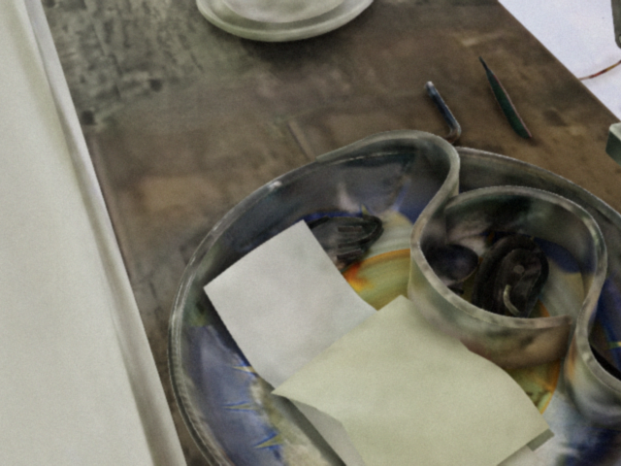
greater camera distance (the hex key at (x=437, y=98), pixel (x=251, y=456)): the hex key at (x=437, y=98)
closer to camera (pixel (x=493, y=291) vs pixel (x=335, y=24)): pixel (x=493, y=291)
range delta the white square paper at (x=290, y=315) minus pixel (x=45, y=291): 0.220 m
